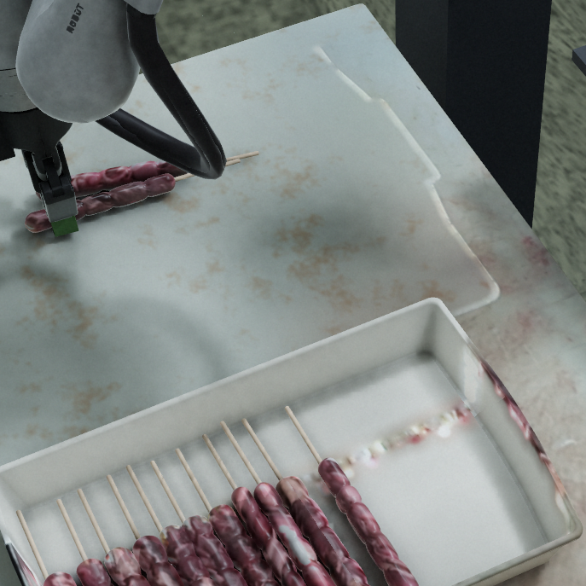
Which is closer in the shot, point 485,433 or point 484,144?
point 485,433

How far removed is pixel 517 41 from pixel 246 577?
0.884 meters

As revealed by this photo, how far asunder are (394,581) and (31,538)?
11.66 inches

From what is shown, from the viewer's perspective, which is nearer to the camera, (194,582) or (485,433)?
(194,582)

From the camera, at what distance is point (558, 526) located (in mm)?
1304

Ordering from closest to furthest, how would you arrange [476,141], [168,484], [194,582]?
[194,582], [168,484], [476,141]

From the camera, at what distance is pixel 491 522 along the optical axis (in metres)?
1.338

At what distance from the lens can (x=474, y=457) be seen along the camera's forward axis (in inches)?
54.36

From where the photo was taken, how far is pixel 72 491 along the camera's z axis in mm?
1379

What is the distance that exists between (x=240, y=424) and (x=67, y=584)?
0.692 feet

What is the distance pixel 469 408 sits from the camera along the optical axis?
141.5 centimetres

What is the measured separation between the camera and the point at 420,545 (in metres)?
1.327

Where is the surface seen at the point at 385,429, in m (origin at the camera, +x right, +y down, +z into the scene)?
(0.078, 0.116, 1.405)

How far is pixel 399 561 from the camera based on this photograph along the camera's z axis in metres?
1.293

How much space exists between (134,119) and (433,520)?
1.426 ft

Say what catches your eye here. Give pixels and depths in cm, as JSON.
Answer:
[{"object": "meat skewer", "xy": [105, 204], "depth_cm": 158.0}]

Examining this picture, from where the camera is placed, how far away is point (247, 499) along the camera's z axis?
4.394 feet

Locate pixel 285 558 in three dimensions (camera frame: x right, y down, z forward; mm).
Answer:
(-6, 209, 1300)
